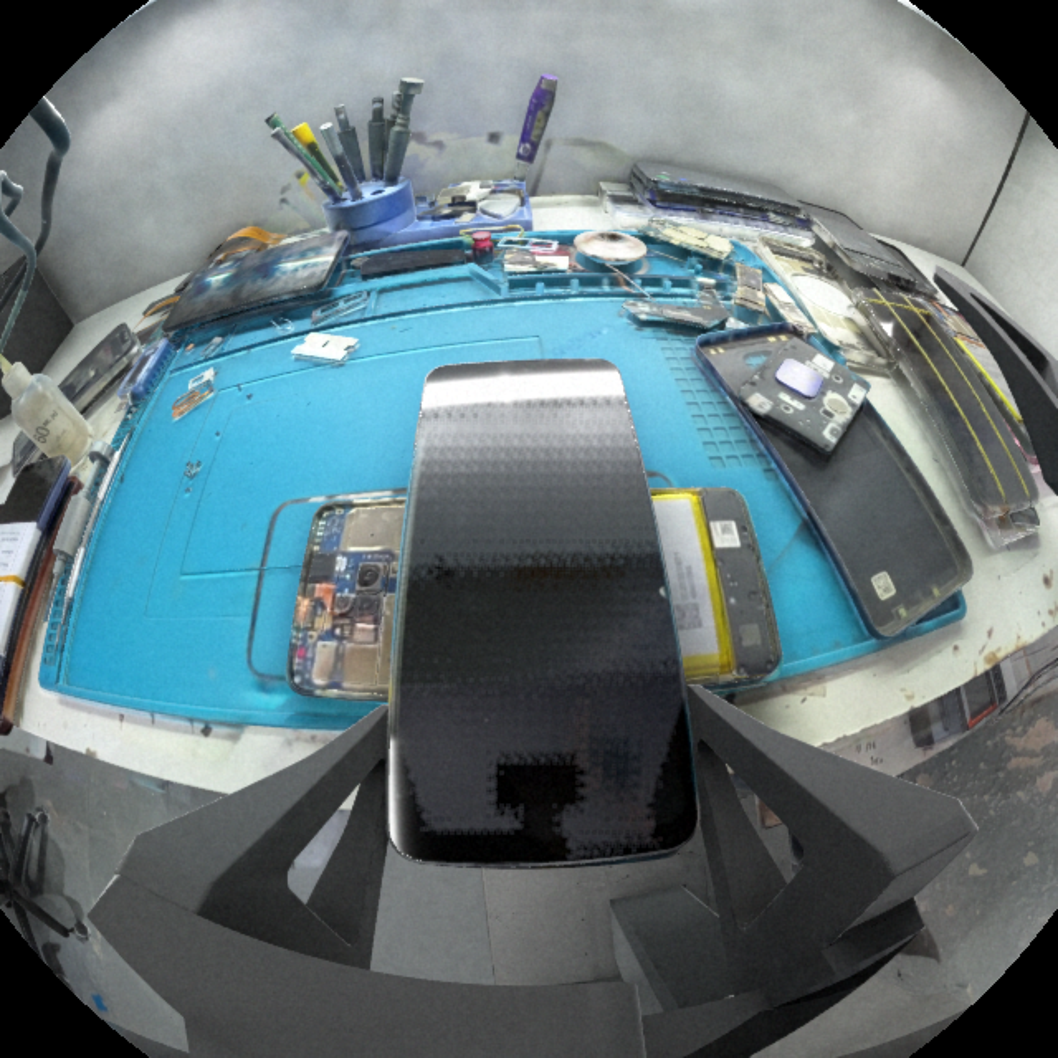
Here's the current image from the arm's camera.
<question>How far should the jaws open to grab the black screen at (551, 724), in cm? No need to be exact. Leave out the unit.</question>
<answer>8</answer>
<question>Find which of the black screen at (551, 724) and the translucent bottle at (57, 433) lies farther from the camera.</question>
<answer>translucent bottle</answer>
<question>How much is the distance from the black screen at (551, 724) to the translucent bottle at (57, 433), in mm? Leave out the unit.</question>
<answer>344</answer>
